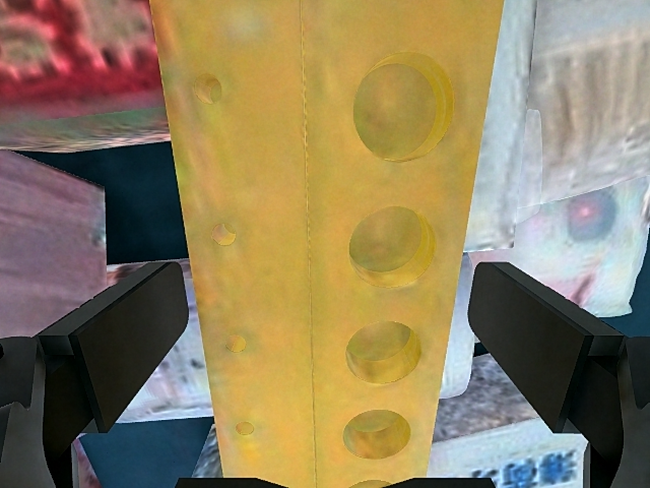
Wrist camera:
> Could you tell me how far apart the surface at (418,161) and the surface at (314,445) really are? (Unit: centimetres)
9.2 centimetres.
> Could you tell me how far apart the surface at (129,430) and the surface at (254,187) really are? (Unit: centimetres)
20.1 centimetres.
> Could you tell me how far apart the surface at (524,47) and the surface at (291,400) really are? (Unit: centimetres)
13.0 centimetres.
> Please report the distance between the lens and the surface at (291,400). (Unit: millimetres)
89 millimetres.
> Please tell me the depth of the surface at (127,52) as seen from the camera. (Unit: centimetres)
7.9 centimetres.
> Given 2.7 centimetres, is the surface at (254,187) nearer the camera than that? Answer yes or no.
No.
